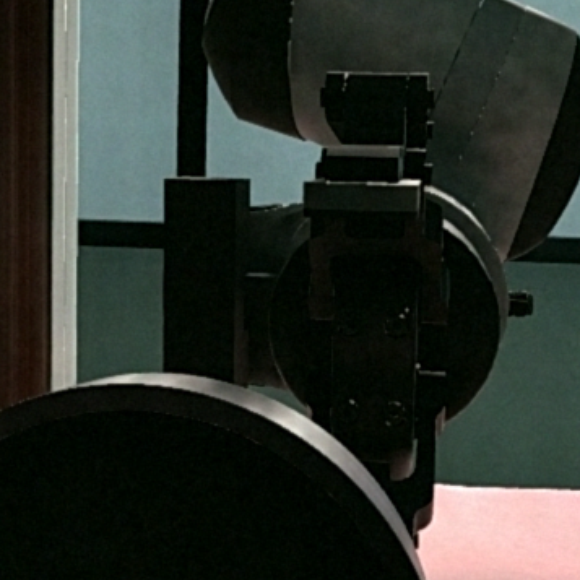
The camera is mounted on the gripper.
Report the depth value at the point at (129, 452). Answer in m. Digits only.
0.133

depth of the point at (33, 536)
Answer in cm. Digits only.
13.6

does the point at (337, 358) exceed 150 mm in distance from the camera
yes

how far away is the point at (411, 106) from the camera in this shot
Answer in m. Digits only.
0.206

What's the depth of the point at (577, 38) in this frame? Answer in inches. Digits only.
14.9

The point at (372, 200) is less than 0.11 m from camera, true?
no

